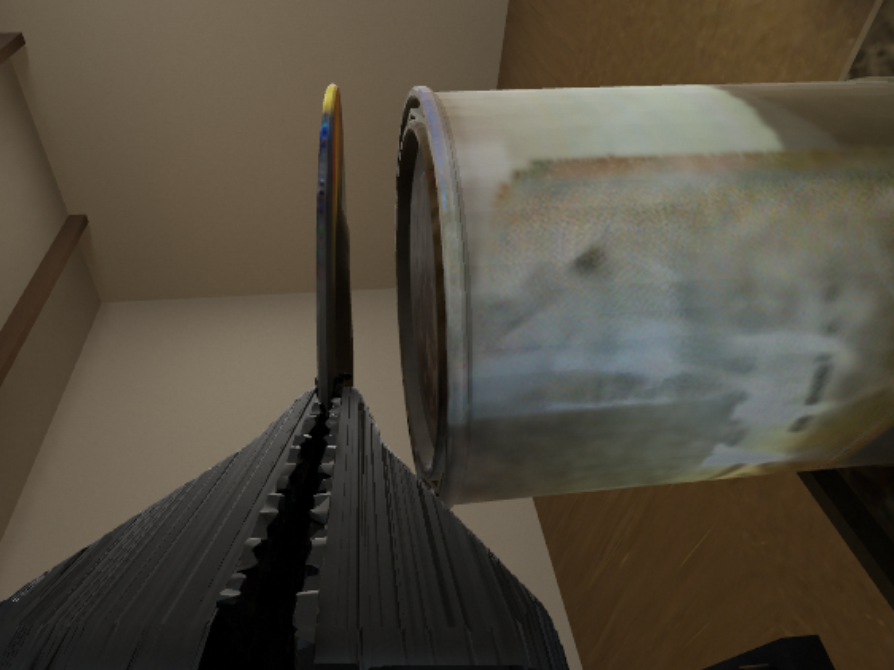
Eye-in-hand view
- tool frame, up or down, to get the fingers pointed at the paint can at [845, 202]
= up
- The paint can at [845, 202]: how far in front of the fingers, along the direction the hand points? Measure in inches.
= 0.6
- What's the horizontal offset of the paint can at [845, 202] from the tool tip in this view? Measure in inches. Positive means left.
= -4.0
